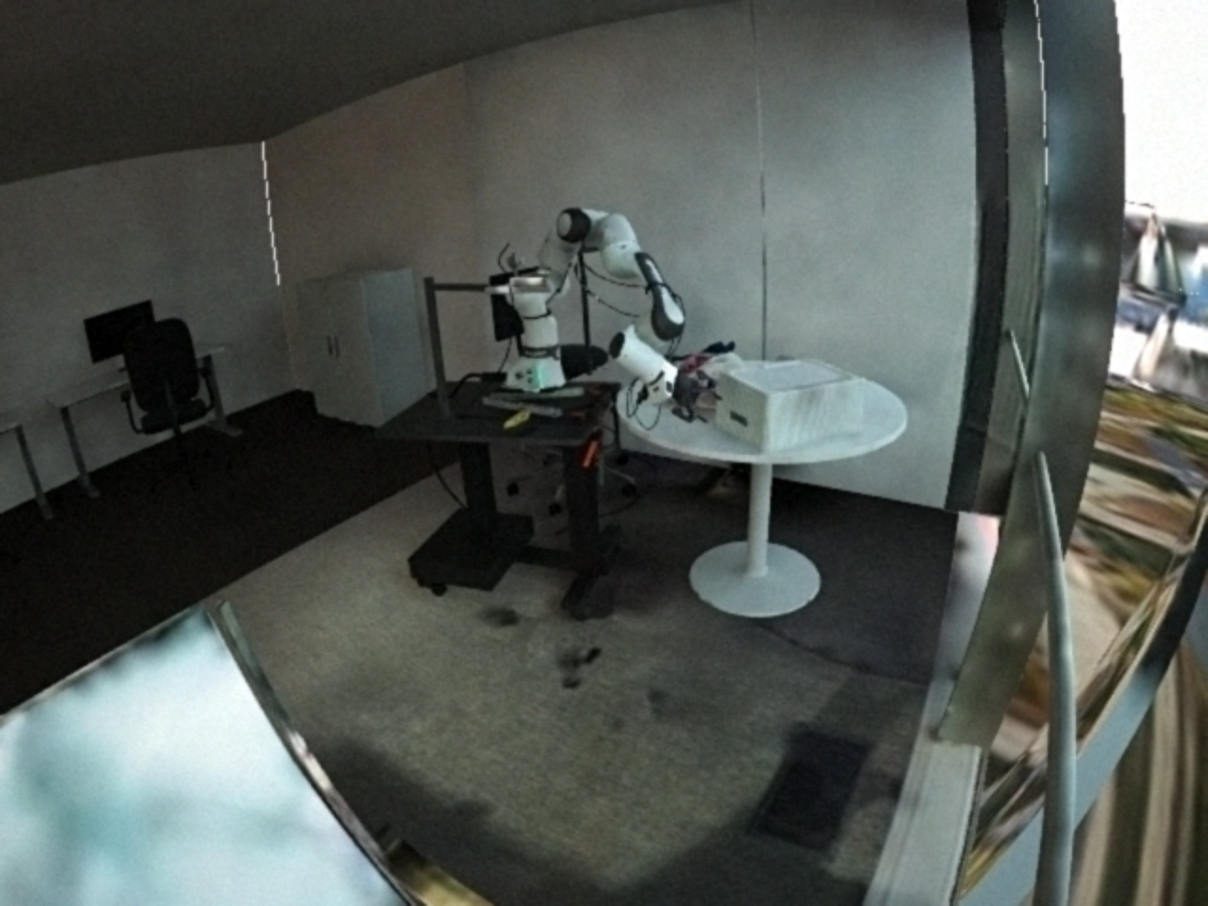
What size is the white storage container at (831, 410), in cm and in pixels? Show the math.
True size: about 44.8 cm
Opposite edges: (715, 415), (862, 394)
Size in the image = sqrt((862 - 715)^2 + (415 - 394)^2) = 148 px
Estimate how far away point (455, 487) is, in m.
3.318
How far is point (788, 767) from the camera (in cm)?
151.7
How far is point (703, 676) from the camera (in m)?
1.896
